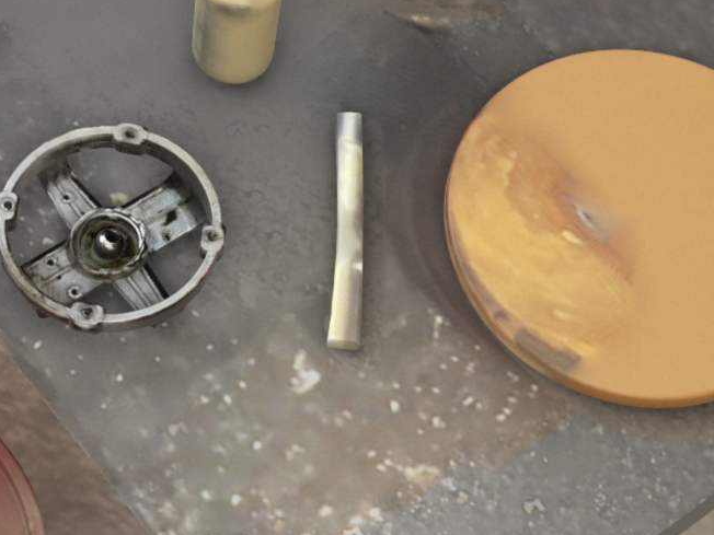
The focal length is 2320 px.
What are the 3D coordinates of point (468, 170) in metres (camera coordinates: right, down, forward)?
(0.056, -0.049, 1.169)

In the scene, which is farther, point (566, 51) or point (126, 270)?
point (566, 51)

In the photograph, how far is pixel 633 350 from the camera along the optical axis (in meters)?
1.131

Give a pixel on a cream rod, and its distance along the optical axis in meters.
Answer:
(349, 206), 1.156 meters

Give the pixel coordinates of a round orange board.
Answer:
(596,221)

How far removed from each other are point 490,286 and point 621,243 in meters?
0.072

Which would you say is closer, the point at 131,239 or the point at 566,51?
the point at 131,239

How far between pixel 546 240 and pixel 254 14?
183 millimetres

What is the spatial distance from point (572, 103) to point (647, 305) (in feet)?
0.392

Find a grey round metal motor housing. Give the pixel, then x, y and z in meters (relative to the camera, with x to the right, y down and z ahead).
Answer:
[44, 288], at (-0.151, 0.010, 1.120)

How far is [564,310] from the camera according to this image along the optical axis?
3.733 feet

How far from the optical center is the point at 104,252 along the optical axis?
1.127m

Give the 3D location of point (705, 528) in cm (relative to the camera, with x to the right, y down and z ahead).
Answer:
(24.2, 18.1, 160.9)

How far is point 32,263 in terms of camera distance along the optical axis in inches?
44.33

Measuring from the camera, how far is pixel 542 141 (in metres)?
1.181

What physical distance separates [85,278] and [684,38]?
1.148ft

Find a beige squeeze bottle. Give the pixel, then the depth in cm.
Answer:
(232, 32), 114.4 cm

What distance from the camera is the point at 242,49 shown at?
3.801 ft

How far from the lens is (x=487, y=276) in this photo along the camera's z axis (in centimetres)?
114.2

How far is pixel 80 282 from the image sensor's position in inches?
44.24
